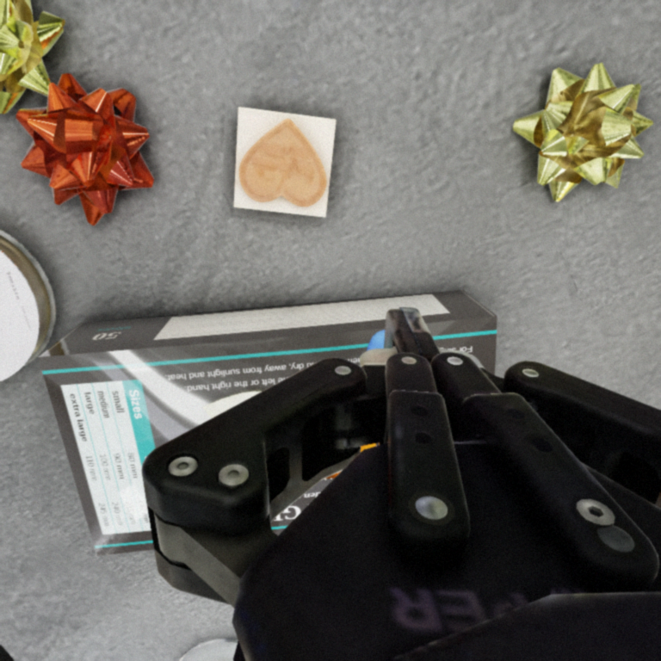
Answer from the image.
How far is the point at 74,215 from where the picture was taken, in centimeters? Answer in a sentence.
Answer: The distance from the camera to the point at 74,215 is 27.3 cm.
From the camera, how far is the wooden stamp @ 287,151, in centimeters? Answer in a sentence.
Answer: The estimated depth of the wooden stamp @ 287,151 from the camera is 24.7 cm.
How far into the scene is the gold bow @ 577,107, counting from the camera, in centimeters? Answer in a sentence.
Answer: The gold bow @ 577,107 sits 26.0 cm from the camera.
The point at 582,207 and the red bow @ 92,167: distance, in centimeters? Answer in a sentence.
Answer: A string stretched from the point at 582,207 to the red bow @ 92,167 would measure 27.8 cm.
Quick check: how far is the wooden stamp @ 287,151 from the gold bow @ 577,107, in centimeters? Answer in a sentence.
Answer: The distance from the wooden stamp @ 287,151 to the gold bow @ 577,107 is 16.2 cm.
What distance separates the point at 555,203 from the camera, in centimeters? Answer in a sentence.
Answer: In camera coordinates, the point at 555,203 has a depth of 28.8 cm.
